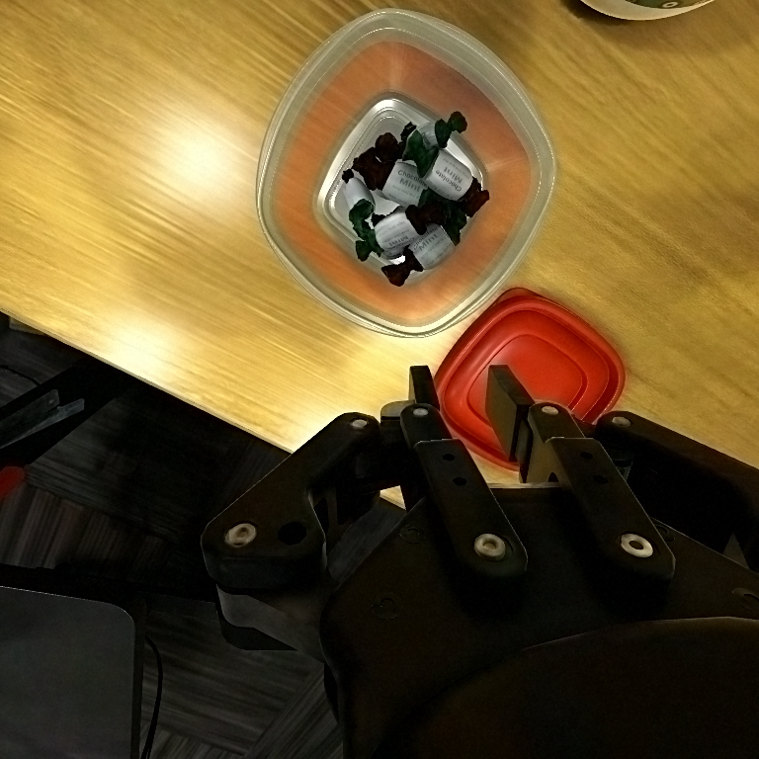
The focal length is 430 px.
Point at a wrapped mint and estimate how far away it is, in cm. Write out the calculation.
Position in the image: (387, 233)
Edges: (355, 251), (443, 207)
Size in pixels = sqrt((443 - 355)^2 + (251 - 207)^2) = 98 px
Real size: about 5.2 cm
Depth = focal length * real size / size in pixels = 430 * 5.2 / 98 = 22.8 cm
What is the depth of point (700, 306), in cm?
27.1
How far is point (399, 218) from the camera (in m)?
0.221
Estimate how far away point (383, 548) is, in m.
0.082
